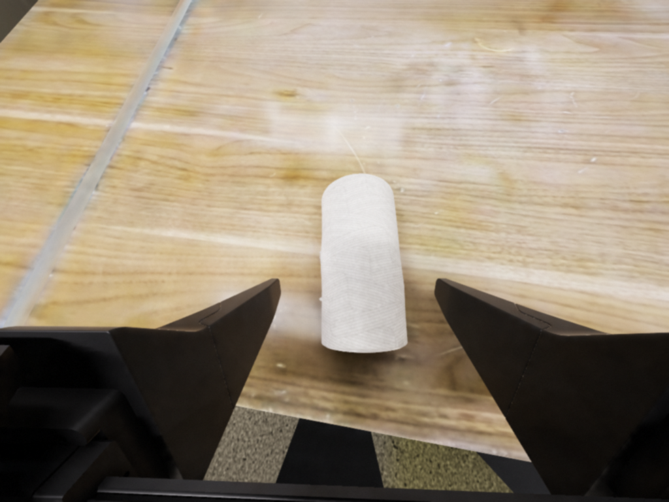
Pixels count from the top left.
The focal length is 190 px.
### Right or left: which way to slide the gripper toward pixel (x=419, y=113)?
right

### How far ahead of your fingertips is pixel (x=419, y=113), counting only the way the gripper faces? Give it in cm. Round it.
13

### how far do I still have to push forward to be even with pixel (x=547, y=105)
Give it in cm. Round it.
13

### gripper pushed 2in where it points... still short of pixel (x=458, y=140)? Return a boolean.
True

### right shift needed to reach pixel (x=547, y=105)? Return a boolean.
True

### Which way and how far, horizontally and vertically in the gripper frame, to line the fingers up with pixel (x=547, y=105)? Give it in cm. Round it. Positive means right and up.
(+19, +12)

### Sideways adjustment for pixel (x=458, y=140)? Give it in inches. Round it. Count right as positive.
+4

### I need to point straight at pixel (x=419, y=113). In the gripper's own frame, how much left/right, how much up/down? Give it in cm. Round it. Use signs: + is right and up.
(+7, +12)

